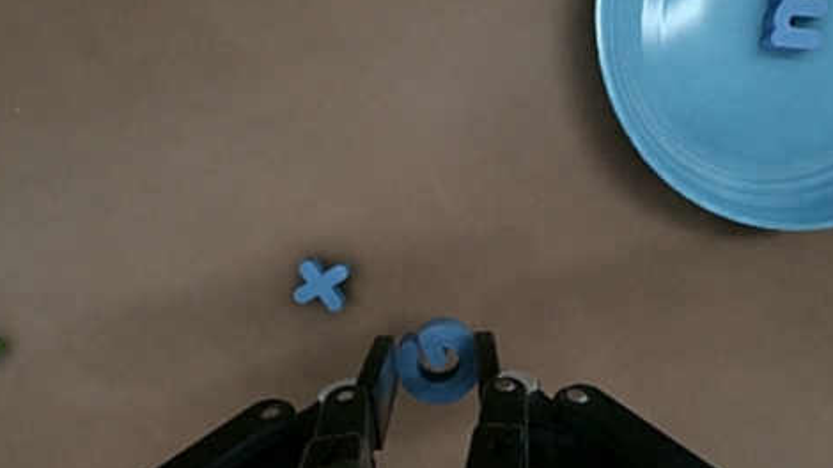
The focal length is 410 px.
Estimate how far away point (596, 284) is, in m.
0.222
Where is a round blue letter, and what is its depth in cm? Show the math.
Position in the image: (410, 373)
Endpoints: (436, 317), (436, 404)
Apparent size = 404 - 317 = 87 px
True size ≈ 3.3 cm
Distance from the camera = focal length · true size / apparent size = 410 · 3.3 / 87 = 15.6 cm
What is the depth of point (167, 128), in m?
0.204
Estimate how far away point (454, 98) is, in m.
0.205
